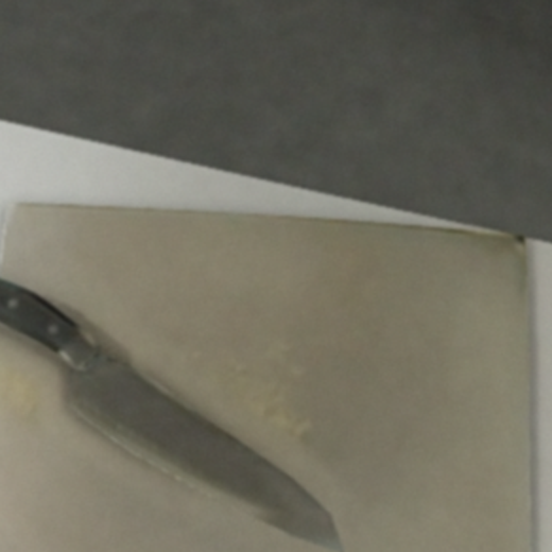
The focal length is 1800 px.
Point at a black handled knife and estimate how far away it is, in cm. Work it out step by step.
Location: (186, 454)
Edge pixels: (122, 446), (164, 387)
Size in pixels = sqrt((164 - 122)**2 + (446 - 387)**2) = 72 px
Actual size ~ 5.0 cm
Depth = focal length * actual size / size in pixels = 1800 * 5.0 / 72 = 125.0 cm
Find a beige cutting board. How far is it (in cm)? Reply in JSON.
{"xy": [210, 314], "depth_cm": 125.9}
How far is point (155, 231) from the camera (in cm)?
129.2
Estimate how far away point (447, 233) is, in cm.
128.8
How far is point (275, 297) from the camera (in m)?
1.265
